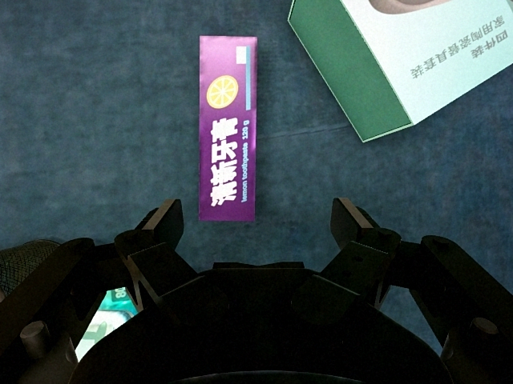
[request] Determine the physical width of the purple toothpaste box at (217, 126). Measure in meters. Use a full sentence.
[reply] The real-world width of the purple toothpaste box at (217, 126) is close to 0.056 m.
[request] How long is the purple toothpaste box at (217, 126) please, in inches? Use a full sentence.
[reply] The object referred to as the purple toothpaste box at (217, 126) is roughly 7.2 in long.
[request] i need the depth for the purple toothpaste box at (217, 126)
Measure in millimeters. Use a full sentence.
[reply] In this image, the depth of the purple toothpaste box at (217, 126) is roughly 260 mm.
